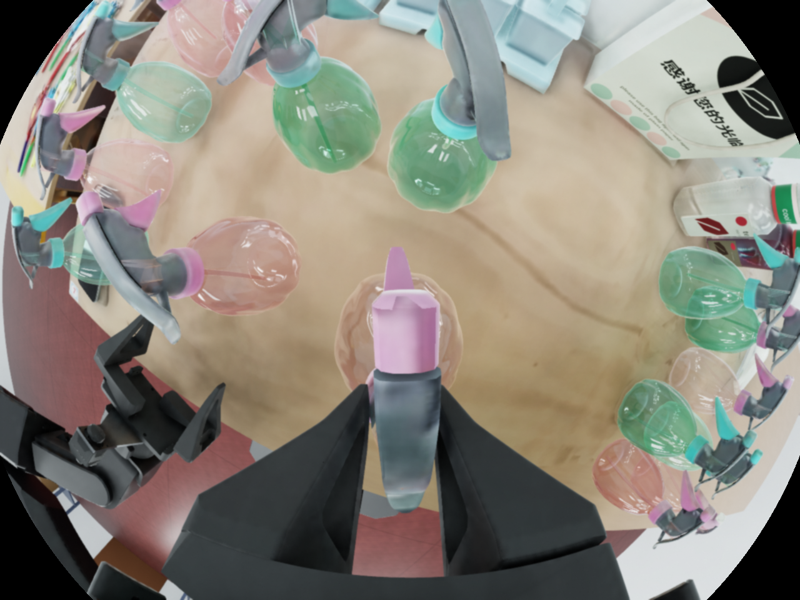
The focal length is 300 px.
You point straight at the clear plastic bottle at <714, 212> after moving 353mm to the right and 92mm up.
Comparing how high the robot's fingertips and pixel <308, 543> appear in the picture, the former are higher.
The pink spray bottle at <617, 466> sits 359mm from the gripper's fingertips.
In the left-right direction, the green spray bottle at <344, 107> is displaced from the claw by 40mm to the left.
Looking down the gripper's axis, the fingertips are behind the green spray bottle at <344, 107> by 118mm.
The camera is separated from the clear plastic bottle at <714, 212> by 188mm.
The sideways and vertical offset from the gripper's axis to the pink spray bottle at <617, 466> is 273mm to the right and 221mm down.
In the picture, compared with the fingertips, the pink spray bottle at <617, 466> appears lower.
